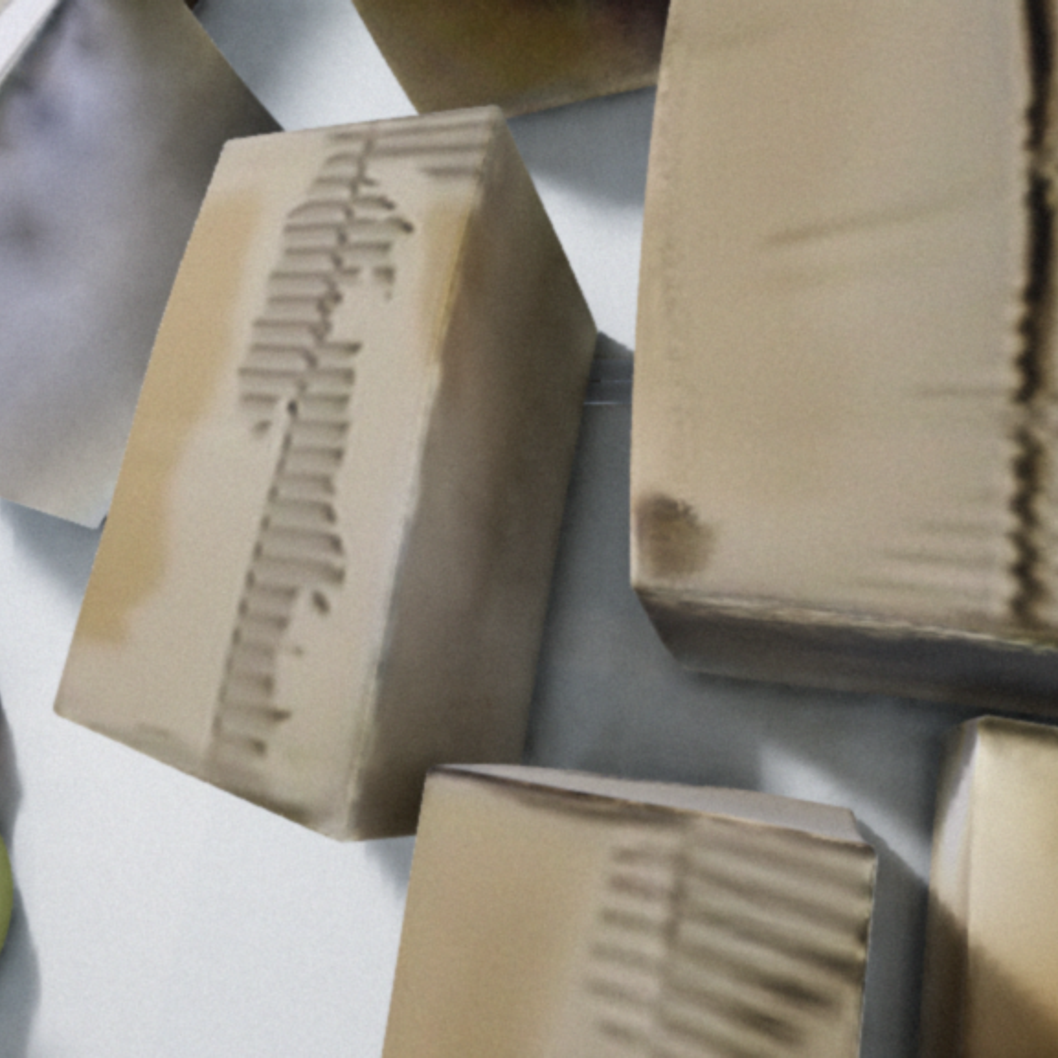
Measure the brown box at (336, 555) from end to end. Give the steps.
Physical span ≈ 19.3 cm
Edges: (265, 809), (462, 108)
Span in pixels = √((462 - 265)² + (809 - 108)²) = 728 px
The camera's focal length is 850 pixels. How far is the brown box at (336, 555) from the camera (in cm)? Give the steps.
Depth = focal length × physical span / span in pixels = 850 × 19.3 / 728 = 22.5 cm
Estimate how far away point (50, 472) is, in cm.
39.8
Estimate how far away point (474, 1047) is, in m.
0.170
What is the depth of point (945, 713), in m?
0.266
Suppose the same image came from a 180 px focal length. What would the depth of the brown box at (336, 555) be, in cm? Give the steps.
Depth = focal length × physical span / span in pixels = 180 × 19.3 / 728 = 4.8 cm
